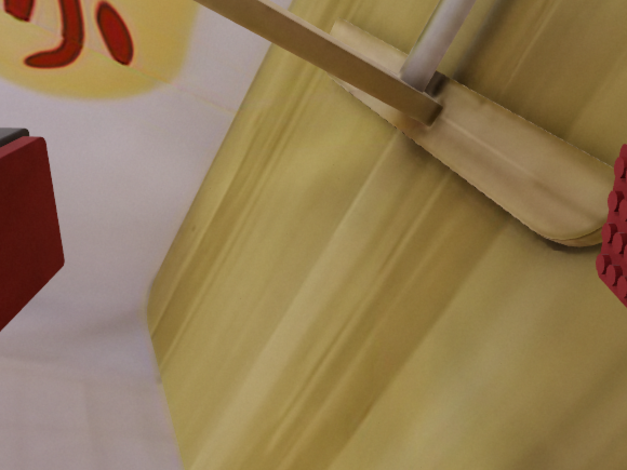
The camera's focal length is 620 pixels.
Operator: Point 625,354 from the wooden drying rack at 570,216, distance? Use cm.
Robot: 4.7
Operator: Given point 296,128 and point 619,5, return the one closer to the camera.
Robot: point 619,5
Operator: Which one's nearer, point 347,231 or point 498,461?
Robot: point 498,461
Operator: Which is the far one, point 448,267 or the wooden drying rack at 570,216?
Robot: point 448,267
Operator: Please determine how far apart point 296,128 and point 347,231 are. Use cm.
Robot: 10.0
